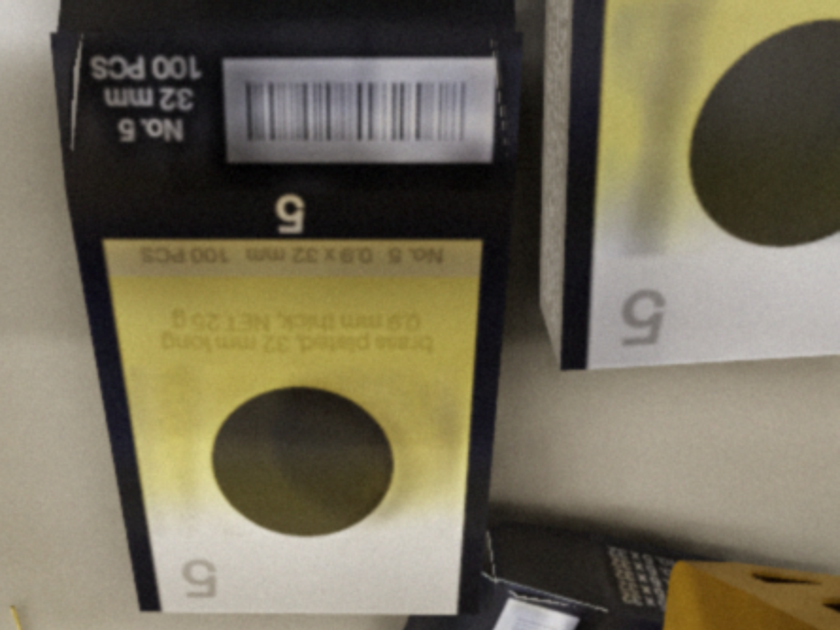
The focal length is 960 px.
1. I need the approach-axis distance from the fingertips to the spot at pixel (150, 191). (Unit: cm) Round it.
About 2 centimeters.
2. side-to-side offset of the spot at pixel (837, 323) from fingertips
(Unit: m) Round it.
0.07 meters right.
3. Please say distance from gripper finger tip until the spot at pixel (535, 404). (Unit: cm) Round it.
About 6 centimeters.
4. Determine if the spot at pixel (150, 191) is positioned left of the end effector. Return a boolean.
True
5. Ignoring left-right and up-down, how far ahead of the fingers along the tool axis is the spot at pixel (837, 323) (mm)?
About 25 millimeters.
